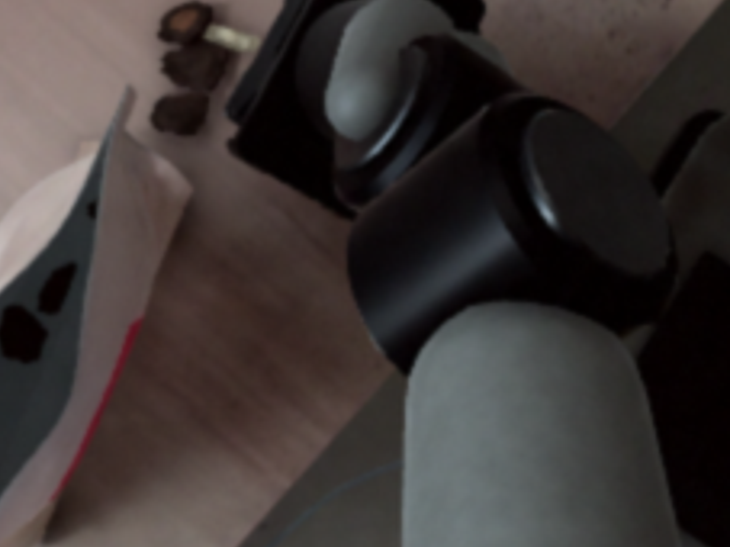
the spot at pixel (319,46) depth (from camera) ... 405 millimeters.
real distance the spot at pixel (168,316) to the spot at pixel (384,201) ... 258 millimeters.
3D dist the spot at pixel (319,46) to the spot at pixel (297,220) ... 142 millimeters.
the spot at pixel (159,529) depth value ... 523 millimeters.
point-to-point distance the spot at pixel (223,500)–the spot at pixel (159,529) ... 32 millimeters.
